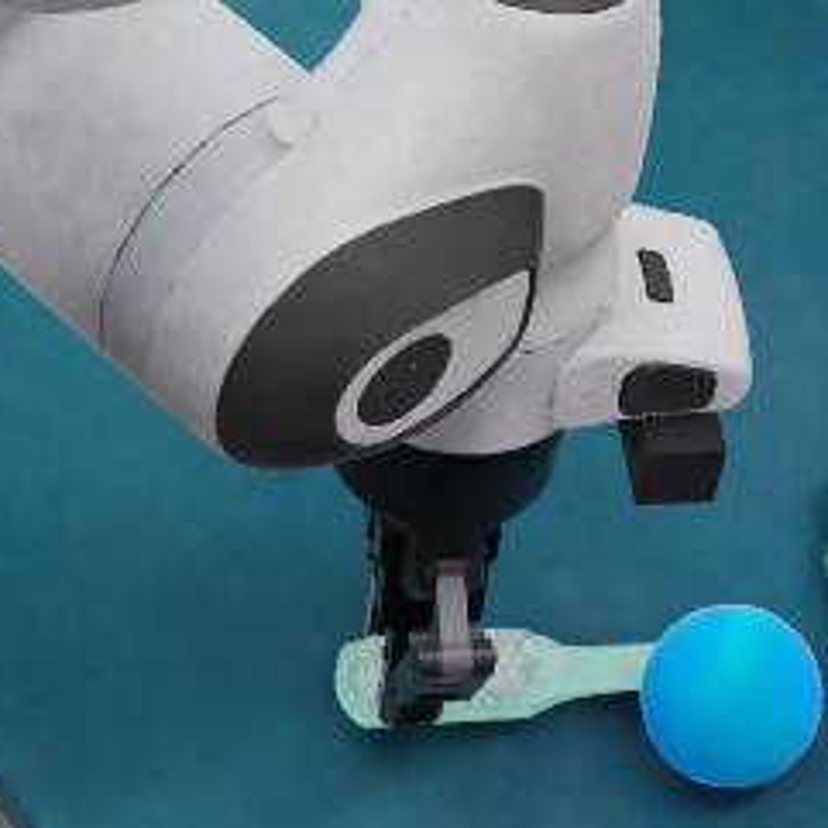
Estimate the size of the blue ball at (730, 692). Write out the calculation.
True size ≈ 6.1 cm
Opposite edges: (730, 604), (730, 786)
Apparent size = 786 - 604 = 182 px
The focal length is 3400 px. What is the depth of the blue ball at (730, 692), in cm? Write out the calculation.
Depth = focal length × true size / apparent size = 3400 × 6.1 / 182 = 114.0 cm
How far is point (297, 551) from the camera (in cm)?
123.6
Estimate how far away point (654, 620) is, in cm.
122.2
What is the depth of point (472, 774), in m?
1.175
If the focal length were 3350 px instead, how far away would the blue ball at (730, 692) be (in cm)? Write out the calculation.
Depth = focal length × true size / apparent size = 3350 × 6.1 / 182 = 112.3 cm
